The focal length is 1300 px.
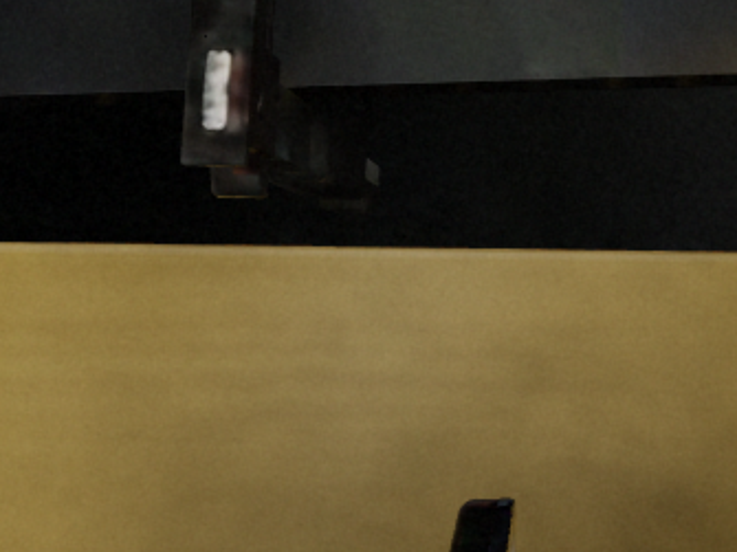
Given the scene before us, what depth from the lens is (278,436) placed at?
336mm

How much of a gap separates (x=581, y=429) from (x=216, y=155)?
0.366 feet

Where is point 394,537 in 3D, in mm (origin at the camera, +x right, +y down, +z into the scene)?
(8, 64, 330)

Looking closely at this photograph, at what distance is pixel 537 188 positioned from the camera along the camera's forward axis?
3.497 ft

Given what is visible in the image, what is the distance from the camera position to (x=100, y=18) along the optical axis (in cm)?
34.8

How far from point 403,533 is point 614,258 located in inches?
3.36

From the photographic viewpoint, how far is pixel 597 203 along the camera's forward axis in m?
1.057

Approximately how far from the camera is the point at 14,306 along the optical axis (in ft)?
1.147

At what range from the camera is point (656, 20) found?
32.2cm

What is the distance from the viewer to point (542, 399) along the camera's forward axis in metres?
0.325

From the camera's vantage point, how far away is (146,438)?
342 millimetres

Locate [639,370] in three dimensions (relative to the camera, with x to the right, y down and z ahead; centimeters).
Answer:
(6.7, 2.4, 32.1)

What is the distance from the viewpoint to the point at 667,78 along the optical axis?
0.323m

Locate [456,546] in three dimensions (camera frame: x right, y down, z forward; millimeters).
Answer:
(10, 28, 140)

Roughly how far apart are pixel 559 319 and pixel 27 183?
2.897ft
